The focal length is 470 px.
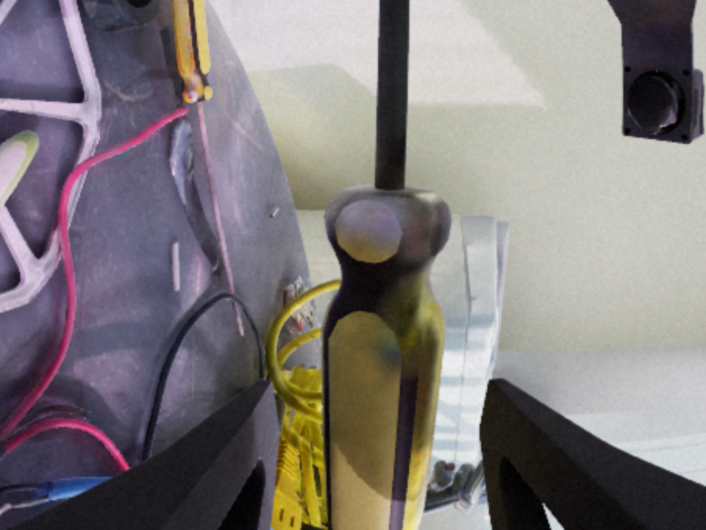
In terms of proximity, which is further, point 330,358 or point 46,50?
point 46,50

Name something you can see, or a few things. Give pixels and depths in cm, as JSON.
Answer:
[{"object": "yellow screwdriver", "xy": [389, 290], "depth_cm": 6.0}, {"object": "black tape roll", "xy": [108, 14], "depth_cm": 15.9}]

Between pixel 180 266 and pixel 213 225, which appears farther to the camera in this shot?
pixel 213 225

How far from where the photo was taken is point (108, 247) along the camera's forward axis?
0.191 m

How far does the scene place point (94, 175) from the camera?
17.9cm

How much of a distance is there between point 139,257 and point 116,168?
4.6cm

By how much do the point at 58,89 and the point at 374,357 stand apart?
168 mm

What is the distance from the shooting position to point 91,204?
0.585ft

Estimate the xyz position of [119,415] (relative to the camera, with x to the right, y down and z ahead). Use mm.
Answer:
(-109, 71, 196)

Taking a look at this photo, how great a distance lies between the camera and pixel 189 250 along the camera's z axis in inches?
10.39

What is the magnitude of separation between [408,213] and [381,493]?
0.043 m

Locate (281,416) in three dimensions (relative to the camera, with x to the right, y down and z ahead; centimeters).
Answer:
(-4.9, 10.4, 31.1)

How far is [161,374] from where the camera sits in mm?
227

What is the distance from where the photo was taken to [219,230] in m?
0.282

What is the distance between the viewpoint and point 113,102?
0.610 ft

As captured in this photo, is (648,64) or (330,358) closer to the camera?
(330,358)

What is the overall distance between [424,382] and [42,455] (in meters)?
0.164

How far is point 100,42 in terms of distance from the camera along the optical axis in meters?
0.171
